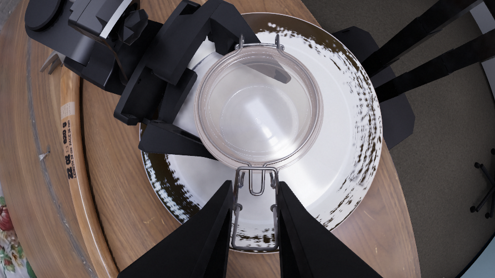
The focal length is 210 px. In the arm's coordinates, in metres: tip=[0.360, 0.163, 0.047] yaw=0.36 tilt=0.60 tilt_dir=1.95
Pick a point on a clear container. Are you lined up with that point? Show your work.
Clear container: at (236, 122)
Spot straight below the gripper: (257, 170)
Offset right in the picture ≈ -0.011 m
Offset up in the picture ≈ 0.036 m
Picture right, in the arm's axes = (cos(yaw), sin(yaw)) = (cos(0.36), sin(0.36)) = (0.936, 0.352)
Picture up, in the arm's axes = (-sin(yaw), cos(yaw)) = (-0.352, 0.936)
Move = offset right × picture right + offset up × picture up = -0.011 × (0.936, 0.352) + 0.036 × (-0.352, 0.936) = (-0.023, 0.030) m
Goal = tip + move = (0.360, 0.163) + (-0.023, 0.030) = (0.337, 0.193) m
Distance to move = √((-0.023)² + 0.030²) = 0.038 m
Lined up (within 0.02 m)? 0.038 ≥ 0.02, so no
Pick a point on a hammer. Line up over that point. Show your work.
Hammer: at (73, 156)
Spot straight below the gripper: (257, 170)
Offset right in the picture ≈ -0.236 m
Offset up in the picture ≈ 0.012 m
Picture right, in the arm's axes = (cos(yaw), sin(yaw)) = (cos(0.36), sin(0.36)) = (0.936, 0.352)
Picture up, in the arm's axes = (-sin(yaw), cos(yaw)) = (-0.352, 0.936)
Move = offset right × picture right + offset up × picture up = -0.236 × (0.936, 0.352) + 0.012 × (-0.352, 0.936) = (-0.225, -0.072) m
Goal = tip + move = (0.360, 0.163) + (-0.225, -0.072) = (0.135, 0.091) m
Distance to move = √((-0.225)² + (-0.072)²) = 0.236 m
Lined up before the move (within 0.02 m)? 0.236 ≥ 0.02, so no
